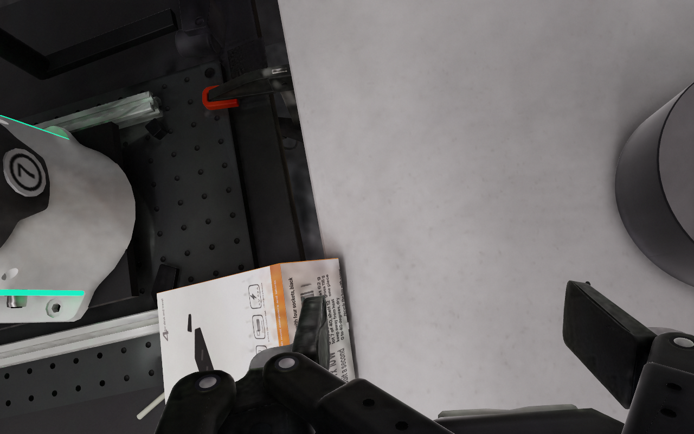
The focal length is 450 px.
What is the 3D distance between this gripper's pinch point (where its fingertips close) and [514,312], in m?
0.11

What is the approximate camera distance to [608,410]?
0.808 feet

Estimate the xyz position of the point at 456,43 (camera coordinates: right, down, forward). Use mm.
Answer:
(73, -115, 297)

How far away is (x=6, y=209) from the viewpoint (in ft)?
0.97

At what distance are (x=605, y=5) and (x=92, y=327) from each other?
47.7 centimetres

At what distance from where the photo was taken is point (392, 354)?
270 millimetres

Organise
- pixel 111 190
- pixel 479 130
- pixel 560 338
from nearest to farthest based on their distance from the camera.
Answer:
pixel 560 338 < pixel 479 130 < pixel 111 190

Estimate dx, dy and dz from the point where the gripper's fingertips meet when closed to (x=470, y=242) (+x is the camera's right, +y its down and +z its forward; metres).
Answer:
(0.041, -0.017, 0.103)

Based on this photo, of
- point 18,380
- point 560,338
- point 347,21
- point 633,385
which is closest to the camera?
point 633,385

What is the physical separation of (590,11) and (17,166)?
15.40 inches

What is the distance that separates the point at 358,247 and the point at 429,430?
0.20 meters

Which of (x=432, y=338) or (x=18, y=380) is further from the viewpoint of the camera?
(x=18, y=380)

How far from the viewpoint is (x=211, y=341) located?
310 mm

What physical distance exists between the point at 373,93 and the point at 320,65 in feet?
0.14

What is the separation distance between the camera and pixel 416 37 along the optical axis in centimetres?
30.3

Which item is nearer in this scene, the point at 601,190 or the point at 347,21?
the point at 601,190

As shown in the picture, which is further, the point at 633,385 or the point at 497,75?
the point at 497,75

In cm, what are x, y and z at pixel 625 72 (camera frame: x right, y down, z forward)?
(17.2, -8.9, 27.6)

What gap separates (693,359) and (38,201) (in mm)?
373

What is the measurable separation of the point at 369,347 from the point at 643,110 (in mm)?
218

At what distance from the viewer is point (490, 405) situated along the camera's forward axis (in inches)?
10.08

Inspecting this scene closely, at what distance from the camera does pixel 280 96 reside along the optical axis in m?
1.27

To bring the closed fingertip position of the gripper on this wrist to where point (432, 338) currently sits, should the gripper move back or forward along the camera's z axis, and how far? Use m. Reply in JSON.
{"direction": "forward", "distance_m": 0.097}

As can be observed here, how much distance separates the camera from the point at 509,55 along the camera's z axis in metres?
0.29

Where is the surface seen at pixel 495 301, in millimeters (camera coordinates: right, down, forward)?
(88, 50, 265)

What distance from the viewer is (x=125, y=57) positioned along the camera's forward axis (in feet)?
1.63

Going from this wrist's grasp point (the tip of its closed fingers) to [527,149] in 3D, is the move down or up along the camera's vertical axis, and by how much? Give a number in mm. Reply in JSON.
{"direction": "up", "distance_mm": 74}
